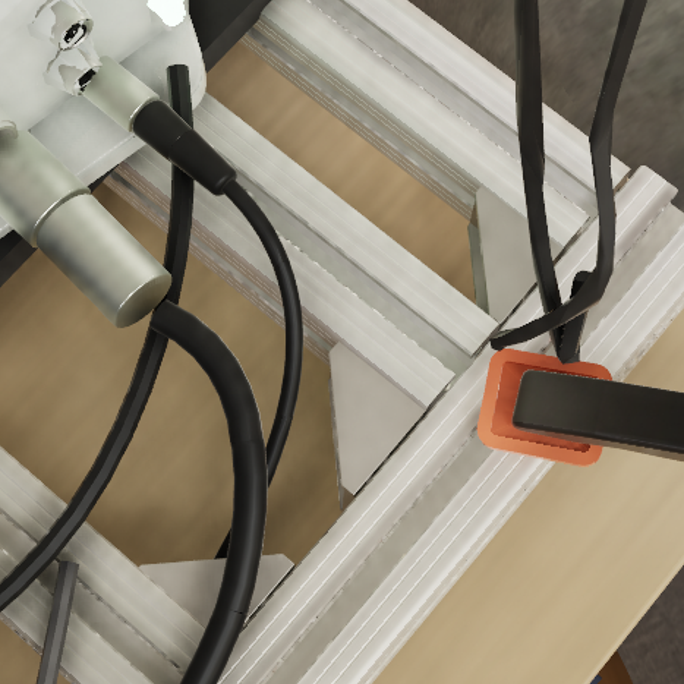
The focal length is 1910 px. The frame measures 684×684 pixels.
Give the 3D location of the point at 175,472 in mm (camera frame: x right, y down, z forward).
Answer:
(-55, 43, 628)

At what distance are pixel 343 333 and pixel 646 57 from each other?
453 mm

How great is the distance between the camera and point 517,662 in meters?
0.610

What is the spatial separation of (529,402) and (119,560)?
0.438 ft

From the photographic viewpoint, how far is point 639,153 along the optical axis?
1.000 m

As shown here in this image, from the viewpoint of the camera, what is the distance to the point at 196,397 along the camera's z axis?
2.090 feet

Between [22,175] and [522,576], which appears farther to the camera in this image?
[522,576]

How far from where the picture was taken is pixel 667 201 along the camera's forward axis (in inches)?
24.47

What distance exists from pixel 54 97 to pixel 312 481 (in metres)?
0.150

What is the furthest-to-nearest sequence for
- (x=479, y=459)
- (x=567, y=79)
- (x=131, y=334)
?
(x=567, y=79) → (x=131, y=334) → (x=479, y=459)

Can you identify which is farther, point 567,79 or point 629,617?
point 567,79

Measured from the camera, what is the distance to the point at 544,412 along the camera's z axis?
57.6cm

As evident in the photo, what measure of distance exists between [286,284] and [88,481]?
84mm

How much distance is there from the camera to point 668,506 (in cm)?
62.7

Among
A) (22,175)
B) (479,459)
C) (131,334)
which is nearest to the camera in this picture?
(22,175)

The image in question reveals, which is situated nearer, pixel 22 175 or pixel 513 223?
pixel 22 175

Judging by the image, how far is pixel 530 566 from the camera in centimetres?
62.0

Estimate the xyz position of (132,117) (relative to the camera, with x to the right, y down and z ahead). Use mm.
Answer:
(-64, -69, 586)

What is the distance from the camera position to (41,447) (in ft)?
2.068

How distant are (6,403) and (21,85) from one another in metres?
0.111

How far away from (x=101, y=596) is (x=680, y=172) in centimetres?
50.8

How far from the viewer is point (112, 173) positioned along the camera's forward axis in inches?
25.50

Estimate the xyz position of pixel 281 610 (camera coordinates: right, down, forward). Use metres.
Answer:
(-0.018, 0.081, 0.577)
